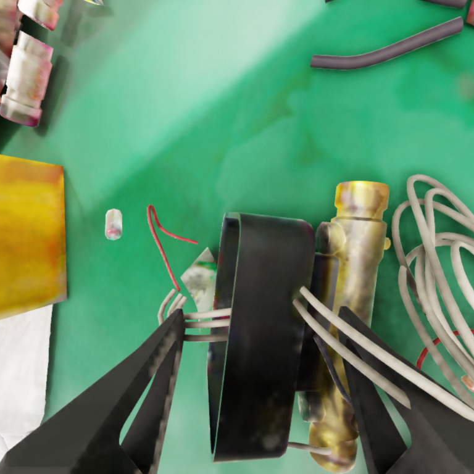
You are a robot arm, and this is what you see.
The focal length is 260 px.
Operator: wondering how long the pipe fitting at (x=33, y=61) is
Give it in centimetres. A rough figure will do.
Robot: 9
